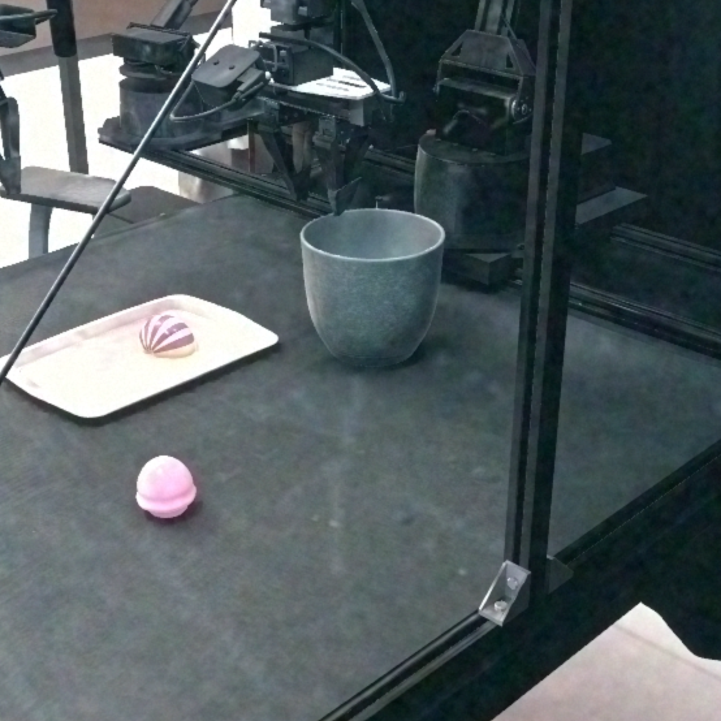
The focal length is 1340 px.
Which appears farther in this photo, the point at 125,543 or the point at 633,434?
the point at 633,434

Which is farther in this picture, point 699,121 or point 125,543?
point 699,121

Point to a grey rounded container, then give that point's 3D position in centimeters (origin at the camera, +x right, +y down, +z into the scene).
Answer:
[365,292], at (0.4, -5.7, 112.4)

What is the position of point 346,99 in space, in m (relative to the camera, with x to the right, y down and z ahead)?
(-0.011, -0.218, 1.134)

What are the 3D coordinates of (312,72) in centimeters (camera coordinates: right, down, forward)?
(-3.9, -23.8, 112.2)

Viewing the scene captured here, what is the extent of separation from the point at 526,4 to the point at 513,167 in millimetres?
334

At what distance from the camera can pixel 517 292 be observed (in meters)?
1.332

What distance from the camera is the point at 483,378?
1.163 meters

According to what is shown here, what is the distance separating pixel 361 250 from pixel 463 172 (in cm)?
16.3

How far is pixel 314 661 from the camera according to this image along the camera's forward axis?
2.693ft

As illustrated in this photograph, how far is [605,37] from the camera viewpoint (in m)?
1.533

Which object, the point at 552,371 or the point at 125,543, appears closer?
the point at 552,371

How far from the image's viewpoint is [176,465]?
95.6cm

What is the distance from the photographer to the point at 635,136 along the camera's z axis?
60.14 inches

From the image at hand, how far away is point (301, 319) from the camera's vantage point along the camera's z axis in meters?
1.270

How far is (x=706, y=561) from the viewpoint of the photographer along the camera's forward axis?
1.552 metres

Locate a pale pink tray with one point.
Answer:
(90,384)

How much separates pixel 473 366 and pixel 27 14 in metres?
0.505

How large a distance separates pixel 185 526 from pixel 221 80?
13.94 inches
